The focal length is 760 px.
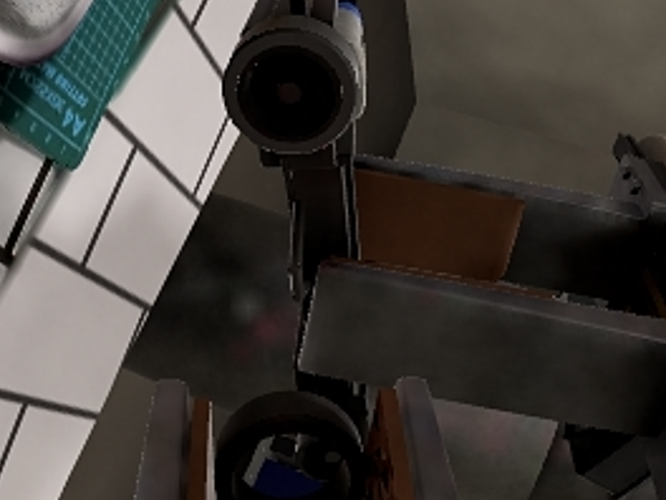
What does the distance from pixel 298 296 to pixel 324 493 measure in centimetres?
3.9

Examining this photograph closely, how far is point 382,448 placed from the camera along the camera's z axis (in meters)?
0.087

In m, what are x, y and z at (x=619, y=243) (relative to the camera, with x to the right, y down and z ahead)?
(0.075, -0.002, 0.189)

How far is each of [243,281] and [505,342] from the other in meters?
0.365

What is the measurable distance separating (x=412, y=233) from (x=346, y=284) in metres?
0.049

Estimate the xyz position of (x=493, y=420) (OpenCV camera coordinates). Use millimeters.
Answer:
(98, 102, 445)

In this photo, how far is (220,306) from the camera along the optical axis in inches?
19.60

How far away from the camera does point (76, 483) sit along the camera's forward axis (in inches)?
69.89

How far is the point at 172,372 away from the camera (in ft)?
1.729

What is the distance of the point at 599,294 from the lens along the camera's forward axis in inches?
7.80

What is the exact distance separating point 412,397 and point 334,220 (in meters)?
0.059

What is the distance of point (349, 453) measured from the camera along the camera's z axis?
98mm

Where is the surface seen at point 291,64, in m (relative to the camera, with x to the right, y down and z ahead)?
(-0.006, -0.028, 0.114)

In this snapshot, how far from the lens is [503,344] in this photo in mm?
147

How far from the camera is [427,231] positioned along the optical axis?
186mm

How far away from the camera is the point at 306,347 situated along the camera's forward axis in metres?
0.152
